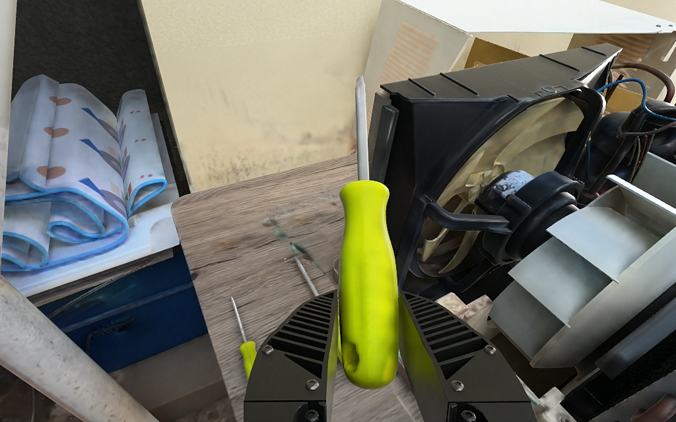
What depth would a depth sensor at the camera report for the yellow-green screwdriver @ 375,256, in mm?

~150mm

depth from camera for the point at 547,107
[mm]

~324mm

Which of these is closer to the viewer: the point at 666,38 or the point at 565,252?

the point at 565,252

The point at 546,116 — depth, in mm?

~369mm

From where this photo was taken, how far away is the point at 94,278, in mm?

~630mm

The point at 143,128 vs the point at 494,293: is the first one farther from the camera?

yes

